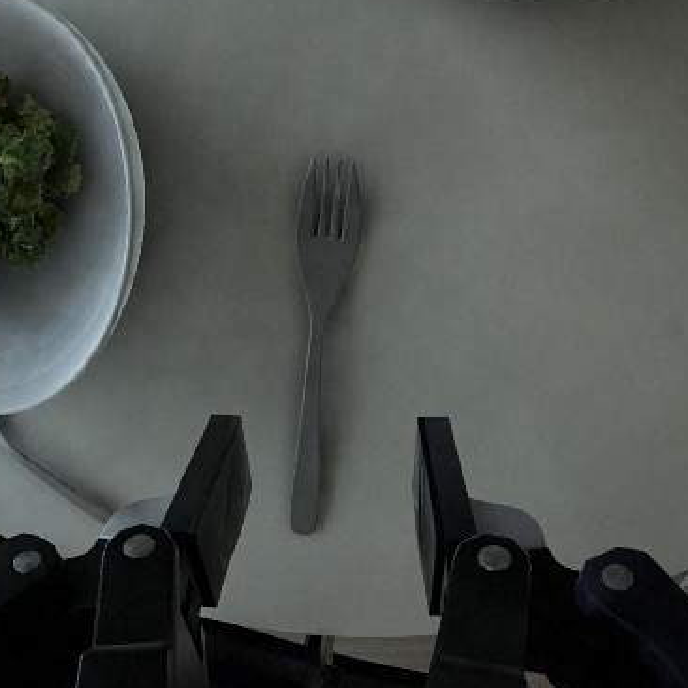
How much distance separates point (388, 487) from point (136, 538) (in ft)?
0.685

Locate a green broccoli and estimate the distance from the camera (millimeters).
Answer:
(38,166), 185 millimeters

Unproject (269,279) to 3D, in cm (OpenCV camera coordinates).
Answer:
(-3.3, -2.9, 23.8)

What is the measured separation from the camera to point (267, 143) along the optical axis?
21.8 cm

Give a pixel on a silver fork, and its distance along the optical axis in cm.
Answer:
[339, 254], 23.1 cm

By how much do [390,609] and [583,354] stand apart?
0.192 meters

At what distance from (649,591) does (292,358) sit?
0.658ft

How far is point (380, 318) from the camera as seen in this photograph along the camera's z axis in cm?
24.3

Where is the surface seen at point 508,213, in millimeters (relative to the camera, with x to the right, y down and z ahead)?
(71, -56, 224)

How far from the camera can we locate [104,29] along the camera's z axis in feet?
0.656

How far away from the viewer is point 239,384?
0.257 metres

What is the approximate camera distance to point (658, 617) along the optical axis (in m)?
0.060

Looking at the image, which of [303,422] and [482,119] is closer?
[482,119]

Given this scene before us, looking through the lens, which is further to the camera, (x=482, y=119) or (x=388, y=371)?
(x=388, y=371)

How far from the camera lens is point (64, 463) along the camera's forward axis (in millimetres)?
280

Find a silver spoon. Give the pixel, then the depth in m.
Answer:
[72, 495], 0.276 m

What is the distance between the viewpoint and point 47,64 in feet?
0.618

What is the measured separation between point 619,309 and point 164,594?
23.4 cm

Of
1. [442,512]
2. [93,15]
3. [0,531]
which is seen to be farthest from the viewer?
[0,531]

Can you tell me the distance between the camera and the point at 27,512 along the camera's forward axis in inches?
11.65
